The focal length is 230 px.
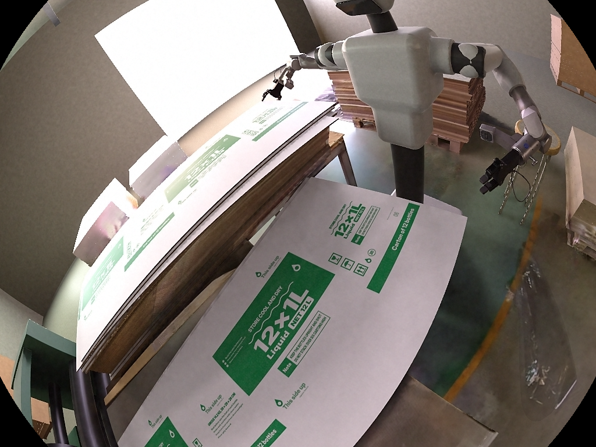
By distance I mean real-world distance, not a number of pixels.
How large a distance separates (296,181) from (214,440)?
2.946ft

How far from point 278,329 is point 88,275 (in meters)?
1.080

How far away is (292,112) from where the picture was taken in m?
0.848

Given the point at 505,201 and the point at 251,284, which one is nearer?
the point at 251,284

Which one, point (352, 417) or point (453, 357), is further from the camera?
point (453, 357)

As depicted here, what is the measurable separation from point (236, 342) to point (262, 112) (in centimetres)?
94.7

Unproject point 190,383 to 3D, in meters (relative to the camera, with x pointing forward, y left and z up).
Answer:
(0.521, 0.321, -0.479)

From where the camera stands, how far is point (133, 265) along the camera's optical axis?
656 mm

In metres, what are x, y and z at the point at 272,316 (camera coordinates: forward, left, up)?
(0.577, 0.067, -0.248)

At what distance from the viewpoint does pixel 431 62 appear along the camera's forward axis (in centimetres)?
39.9

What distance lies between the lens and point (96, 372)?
2.235ft

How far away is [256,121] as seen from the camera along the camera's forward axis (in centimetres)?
93.6

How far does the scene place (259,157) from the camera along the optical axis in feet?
2.323

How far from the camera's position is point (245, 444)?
0.371m

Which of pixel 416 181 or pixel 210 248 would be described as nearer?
pixel 210 248

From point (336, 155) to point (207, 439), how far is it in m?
1.199

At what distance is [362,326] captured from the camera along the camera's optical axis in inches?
18.79
